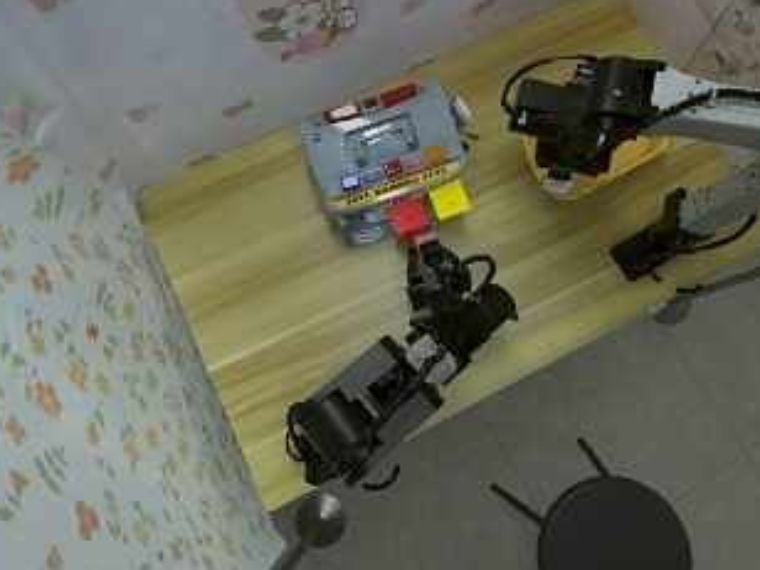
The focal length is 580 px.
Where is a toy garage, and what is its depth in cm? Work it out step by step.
Position in the image: (393, 191)
Edges: (320, 187), (461, 141)
Size in pixels = sqrt((461 - 320)^2 + (187 - 141)^2) = 148 px
Actual size ≈ 23.0 cm
Distance = focal length * actual size / size in pixels = 580 * 23.0 / 148 = 90.1 cm
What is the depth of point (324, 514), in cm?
157.7
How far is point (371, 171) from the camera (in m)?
0.88
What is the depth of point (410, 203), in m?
0.91
